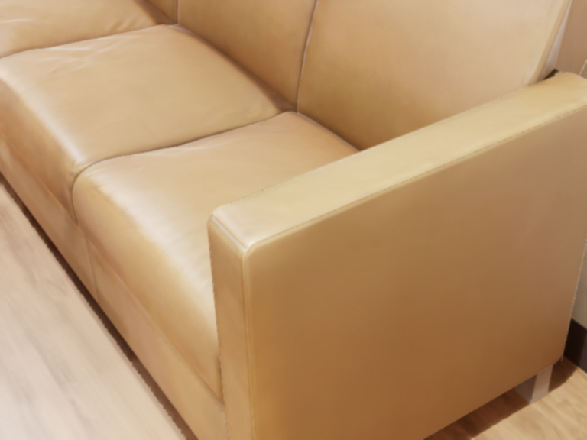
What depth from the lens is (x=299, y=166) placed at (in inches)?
66.37

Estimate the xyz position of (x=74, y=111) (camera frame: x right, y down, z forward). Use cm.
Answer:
(-45.9, -22.7, 186.5)

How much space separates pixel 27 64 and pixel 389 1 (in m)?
0.90

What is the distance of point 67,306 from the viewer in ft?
6.76

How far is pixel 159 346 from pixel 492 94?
733mm

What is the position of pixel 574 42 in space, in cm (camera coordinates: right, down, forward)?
(46.2, -29.2, 146.5)

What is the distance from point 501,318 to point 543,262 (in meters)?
0.12

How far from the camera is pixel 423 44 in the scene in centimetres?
157.6

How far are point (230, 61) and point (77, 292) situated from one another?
0.65 m

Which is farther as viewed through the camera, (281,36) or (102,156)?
(281,36)

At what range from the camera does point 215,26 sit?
7.050 ft

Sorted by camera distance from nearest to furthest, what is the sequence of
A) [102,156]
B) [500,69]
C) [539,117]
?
[539,117] → [500,69] → [102,156]

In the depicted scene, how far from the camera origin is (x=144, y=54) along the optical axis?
2117 mm

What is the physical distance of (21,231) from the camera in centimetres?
230.5

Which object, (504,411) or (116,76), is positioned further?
(116,76)

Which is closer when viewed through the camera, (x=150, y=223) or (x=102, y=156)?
(x=150, y=223)

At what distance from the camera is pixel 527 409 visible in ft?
5.82

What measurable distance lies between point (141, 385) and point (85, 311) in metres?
0.28

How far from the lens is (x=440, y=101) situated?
155.6cm

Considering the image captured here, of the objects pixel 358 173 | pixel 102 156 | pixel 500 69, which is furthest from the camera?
pixel 102 156

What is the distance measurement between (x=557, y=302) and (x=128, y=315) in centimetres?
80.6

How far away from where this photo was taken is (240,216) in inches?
45.34

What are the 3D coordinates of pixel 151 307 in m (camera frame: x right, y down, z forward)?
(-0.244, 0.150, 1.531)
